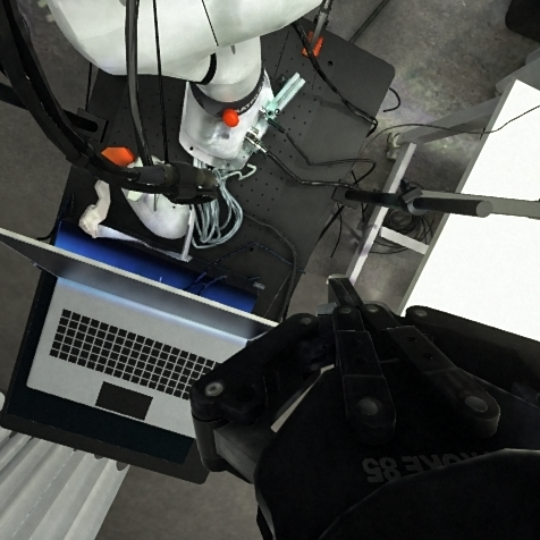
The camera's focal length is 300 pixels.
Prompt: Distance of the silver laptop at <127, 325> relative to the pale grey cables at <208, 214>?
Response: 28.2 cm

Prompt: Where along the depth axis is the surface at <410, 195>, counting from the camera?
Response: 36.0 cm

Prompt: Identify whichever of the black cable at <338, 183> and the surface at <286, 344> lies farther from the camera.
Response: The black cable at <338, 183>

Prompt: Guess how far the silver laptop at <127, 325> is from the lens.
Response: 63.6 cm

